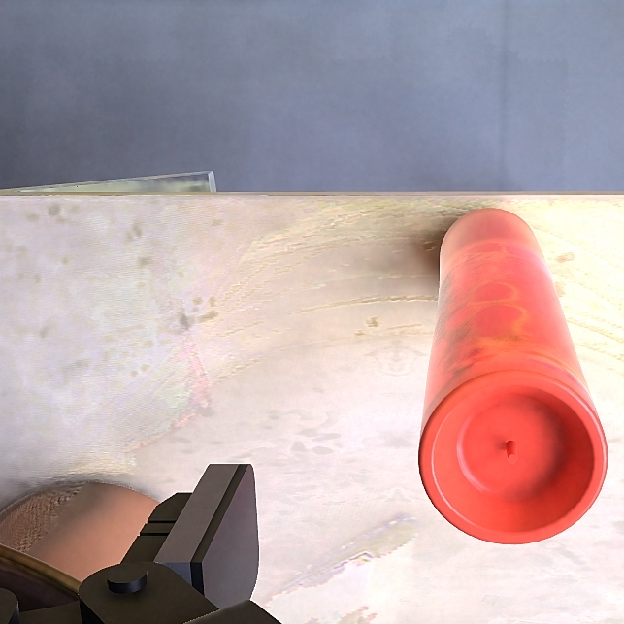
Question: what correction lines the end effector up with the red candle? horizontal and vertical
Answer: 4 mm left, 1 mm up

Question: Forward gap along the tool axis between gripper tips and the red candle?
Answer: 32 mm

Question: Where does point <425, 419> sit, left or right, with respect to the gripper?
Answer: left

Question: alignment move for point <449, 435>?
Answer: 10 mm left, 1 mm up

Question: In the approach direction, what's the distance between the fingertips and point <449, 435>?
Answer: 28 mm

Question: Does point <424, 456> sit on the left-hand side of the gripper in this picture? Reply YES or NO.
Answer: YES

Question: How far does the arm still need to advance before the fingertips are even with point <424, 456>?
Answer: 24 mm

Question: Report the depth value at point <425, 419>.
Answer: 211 mm

